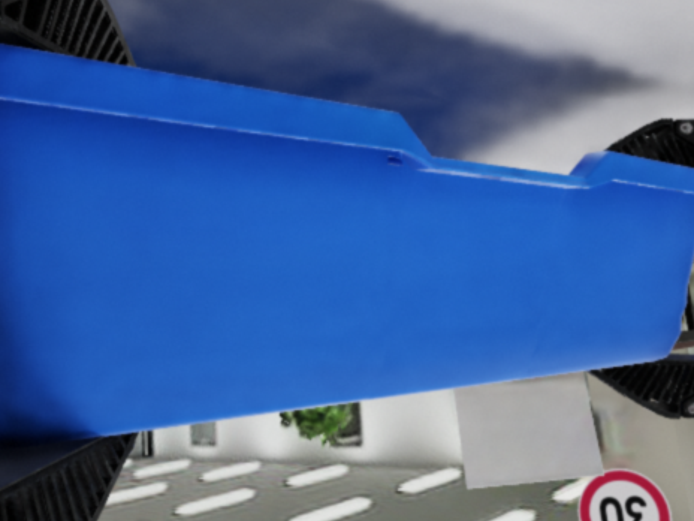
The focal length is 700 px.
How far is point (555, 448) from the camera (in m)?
1.693
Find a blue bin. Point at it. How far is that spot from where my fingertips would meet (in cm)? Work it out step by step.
Where the fingertips would meet: pixel (121, 260), depth: about 19.3 cm
Blue bin: pixel (232, 279), depth: about 16.6 cm
Ahead = object depth - fingertip depth = 16.6 - 19.3 = -2.7 cm
Right of the fingertips: about 3.6 cm
Down from the fingertips: about 0.3 cm
Distance = sqrt(ahead^2 + right^2 + down^2) = sqrt((-2.7)^2 + 3.6^2 + 0.3^2) = 4.5 cm
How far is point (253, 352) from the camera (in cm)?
17.3
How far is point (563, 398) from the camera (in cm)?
173.4
